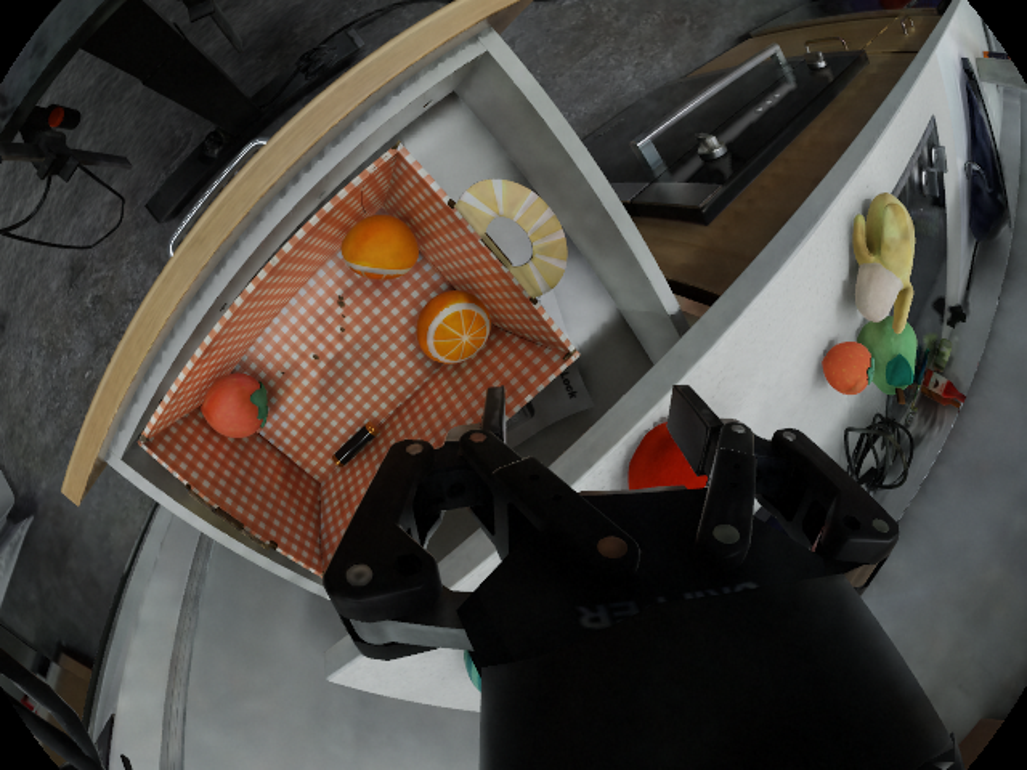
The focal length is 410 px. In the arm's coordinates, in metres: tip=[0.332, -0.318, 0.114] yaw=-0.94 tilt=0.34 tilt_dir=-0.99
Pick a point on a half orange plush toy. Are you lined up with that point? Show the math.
Half orange plush toy: at (458, 321)
Going straight down, the gripper lands at: (485, 312)
Offset right in the image ~ -0.023 m
Offset up in the image ~ -0.002 m
Image right, in the arm's axes = (cos(yaw), sin(yaw)) = (cos(-0.94), sin(-0.94)) = (0.590, -0.808)
Image up, in the arm's axes = (-sin(yaw), cos(yaw)) = (0.808, 0.590)
Move = offset right * image right + offset up * image up = -0.023 * (0.590, -0.808) + (-0.002) * (0.808, 0.590) = (-0.015, 0.017) m
New position = tip + move = (0.332, -0.318) + (-0.015, 0.017) = (0.317, -0.301) m
Length of the move = sqrt((-0.015)**2 + 0.017**2) = 0.023 m
Lined up (within 0.02 m)? 0.023 >= 0.02, so no
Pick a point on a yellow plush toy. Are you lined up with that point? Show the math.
Yellow plush toy: at (888, 268)
Going straight down, the gripper lands at: (485, 312)
Offset right in the image ~ 0.310 m
Offset up in the image ~ 0.066 m
Image right, in the arm's axes = (cos(yaw), sin(yaw)) = (cos(-0.94), sin(-0.94)) = (0.590, -0.808)
Image up, in the arm's axes = (-sin(yaw), cos(yaw)) = (0.808, 0.590)
Move = offset right * image right + offset up * image up = 0.310 * (0.590, -0.808) + 0.066 * (0.808, 0.590) = (0.236, -0.212) m
New position = tip + move = (0.332, -0.318) + (0.236, -0.212) = (0.568, -0.530) m
Length of the move = sqrt(0.236**2 + (-0.212)**2) = 0.317 m
Lined up (within 0.02 m)? 0.317 >= 0.02, so no
